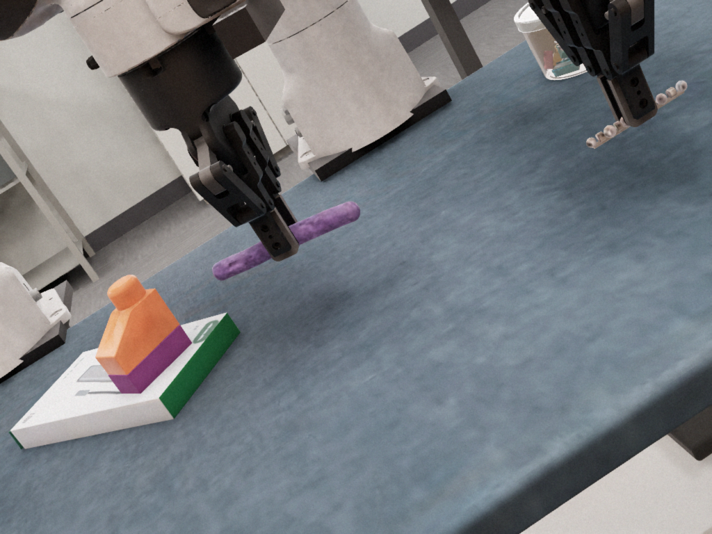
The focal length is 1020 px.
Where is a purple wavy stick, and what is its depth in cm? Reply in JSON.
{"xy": [311, 225], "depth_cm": 75.2}
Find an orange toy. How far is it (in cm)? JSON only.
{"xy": [124, 337], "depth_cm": 80.4}
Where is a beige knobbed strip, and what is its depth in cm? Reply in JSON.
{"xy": [621, 126], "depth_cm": 67.8}
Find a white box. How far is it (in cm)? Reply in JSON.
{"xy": [55, 421], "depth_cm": 85.7}
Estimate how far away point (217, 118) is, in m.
0.713
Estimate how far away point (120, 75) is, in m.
0.696
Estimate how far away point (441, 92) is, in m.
1.126
